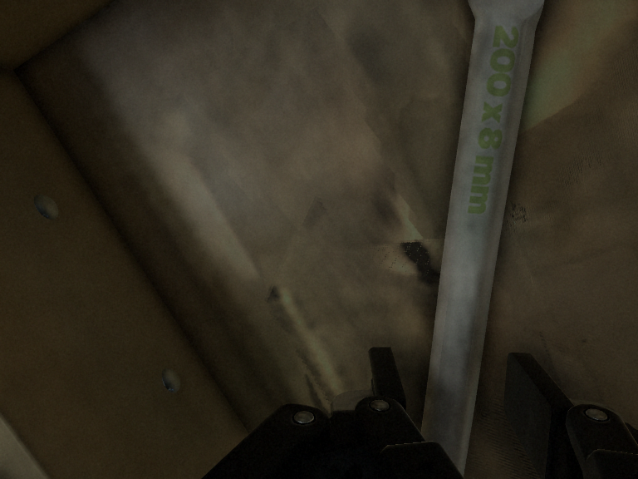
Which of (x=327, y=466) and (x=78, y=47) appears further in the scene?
(x=78, y=47)

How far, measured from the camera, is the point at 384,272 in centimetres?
17.1

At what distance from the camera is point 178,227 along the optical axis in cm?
17.2

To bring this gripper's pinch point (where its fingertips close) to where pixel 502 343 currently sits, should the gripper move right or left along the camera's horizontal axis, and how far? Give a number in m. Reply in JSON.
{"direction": "right", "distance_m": 0.021}

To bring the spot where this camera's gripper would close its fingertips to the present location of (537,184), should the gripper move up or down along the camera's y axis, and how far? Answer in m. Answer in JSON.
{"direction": "up", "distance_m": 0.063}

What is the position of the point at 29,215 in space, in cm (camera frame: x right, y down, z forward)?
(-7.9, -0.6, 13.6)

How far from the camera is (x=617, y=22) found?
15.0cm

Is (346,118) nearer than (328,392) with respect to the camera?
Yes

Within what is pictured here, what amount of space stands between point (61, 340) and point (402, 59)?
4.94 inches

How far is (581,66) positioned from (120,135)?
0.149 meters

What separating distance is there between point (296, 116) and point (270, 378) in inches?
3.69

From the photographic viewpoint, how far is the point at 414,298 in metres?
0.172

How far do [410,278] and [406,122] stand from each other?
52 mm

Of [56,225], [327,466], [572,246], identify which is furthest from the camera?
[572,246]

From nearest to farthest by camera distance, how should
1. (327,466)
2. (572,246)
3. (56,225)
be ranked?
(327,466) < (56,225) < (572,246)

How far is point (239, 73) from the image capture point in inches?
6.29

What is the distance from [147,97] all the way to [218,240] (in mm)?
52

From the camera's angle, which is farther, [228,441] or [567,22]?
[228,441]

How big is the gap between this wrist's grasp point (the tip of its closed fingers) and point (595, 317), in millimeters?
55

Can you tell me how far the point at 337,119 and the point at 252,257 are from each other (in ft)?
0.180

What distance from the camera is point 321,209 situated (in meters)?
0.168

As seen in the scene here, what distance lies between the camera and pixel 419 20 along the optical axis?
0.153m

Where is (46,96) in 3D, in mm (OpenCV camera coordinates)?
(-90, -47, 165)

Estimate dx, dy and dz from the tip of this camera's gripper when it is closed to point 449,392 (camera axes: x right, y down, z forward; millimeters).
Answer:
(1, 6, 0)

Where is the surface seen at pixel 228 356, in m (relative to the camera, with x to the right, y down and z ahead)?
(-0.033, 0.042, 0.181)

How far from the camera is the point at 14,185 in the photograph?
0.136 m

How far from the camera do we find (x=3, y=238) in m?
0.123
